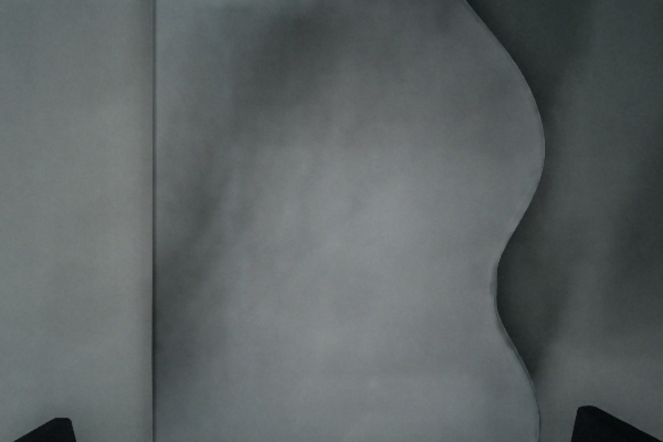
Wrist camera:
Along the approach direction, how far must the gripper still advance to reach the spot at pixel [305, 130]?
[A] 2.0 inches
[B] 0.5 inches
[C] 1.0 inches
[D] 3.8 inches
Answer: [C] 1.0 inches
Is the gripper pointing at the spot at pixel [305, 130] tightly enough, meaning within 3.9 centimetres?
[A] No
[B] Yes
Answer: [A] No
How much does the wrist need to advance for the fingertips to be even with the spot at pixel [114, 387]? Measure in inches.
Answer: 0.9 inches
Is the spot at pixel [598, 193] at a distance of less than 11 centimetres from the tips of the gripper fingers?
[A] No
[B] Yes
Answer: [B] Yes
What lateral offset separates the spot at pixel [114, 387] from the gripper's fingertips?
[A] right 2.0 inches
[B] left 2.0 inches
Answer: [B] left 2.0 inches
